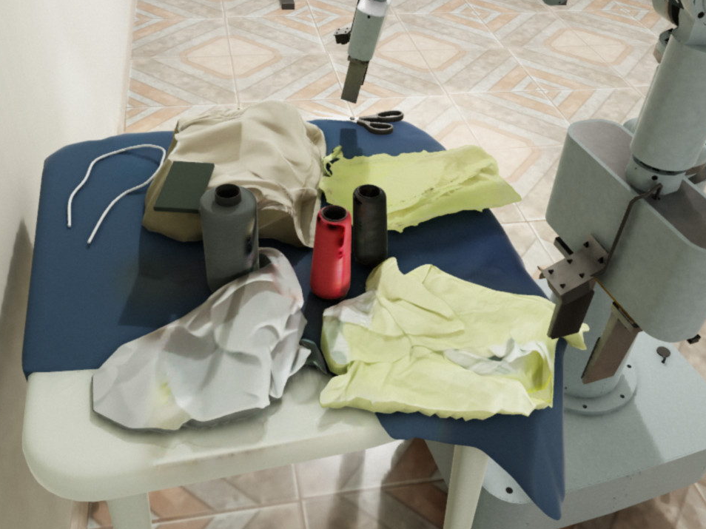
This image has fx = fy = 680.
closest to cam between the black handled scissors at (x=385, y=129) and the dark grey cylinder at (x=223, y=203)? Between the black handled scissors at (x=385, y=129) and the dark grey cylinder at (x=223, y=203), the lens is nearest to the dark grey cylinder.
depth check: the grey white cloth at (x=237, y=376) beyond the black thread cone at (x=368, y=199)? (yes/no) No.
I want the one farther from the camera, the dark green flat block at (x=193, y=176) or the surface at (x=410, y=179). Of the dark green flat block at (x=193, y=176) and the surface at (x=410, y=179), the one sitting further away is the surface at (x=410, y=179).
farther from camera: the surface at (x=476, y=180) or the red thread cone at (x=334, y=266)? Of the pair the surface at (x=476, y=180) and the red thread cone at (x=334, y=266), the one farther out is the surface at (x=476, y=180).
